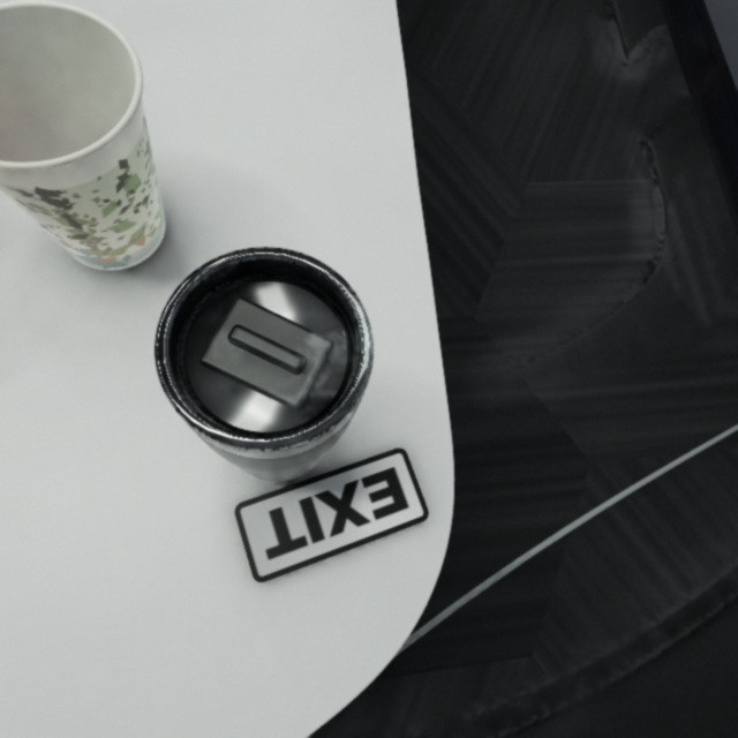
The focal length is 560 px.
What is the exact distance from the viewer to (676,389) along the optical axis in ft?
3.72

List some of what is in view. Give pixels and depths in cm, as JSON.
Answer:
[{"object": "sticker card", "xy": [352, 491], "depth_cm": 31.0}, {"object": "black tumbler lid", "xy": [235, 333], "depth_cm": 18.8}]

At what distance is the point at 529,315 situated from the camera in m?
1.14

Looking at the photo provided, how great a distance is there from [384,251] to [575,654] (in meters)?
0.89

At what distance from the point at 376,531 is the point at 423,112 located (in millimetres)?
1171

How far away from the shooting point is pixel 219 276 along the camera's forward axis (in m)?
0.19

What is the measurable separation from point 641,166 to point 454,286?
0.56m

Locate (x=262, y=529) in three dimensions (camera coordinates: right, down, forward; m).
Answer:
(-0.057, 0.086, 0.299)

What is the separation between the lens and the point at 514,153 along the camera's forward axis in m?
1.26

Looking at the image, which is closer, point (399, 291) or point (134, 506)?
point (134, 506)

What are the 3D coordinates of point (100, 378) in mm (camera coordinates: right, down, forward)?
(-151, 6, 316)

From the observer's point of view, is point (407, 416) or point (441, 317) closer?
point (407, 416)

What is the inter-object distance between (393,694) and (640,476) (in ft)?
1.96

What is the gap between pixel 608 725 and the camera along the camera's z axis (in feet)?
3.07

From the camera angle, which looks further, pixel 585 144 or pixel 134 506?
pixel 585 144

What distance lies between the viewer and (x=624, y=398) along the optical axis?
3.655 feet

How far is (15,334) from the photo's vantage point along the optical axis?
318mm

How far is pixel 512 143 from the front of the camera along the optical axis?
1.27 m
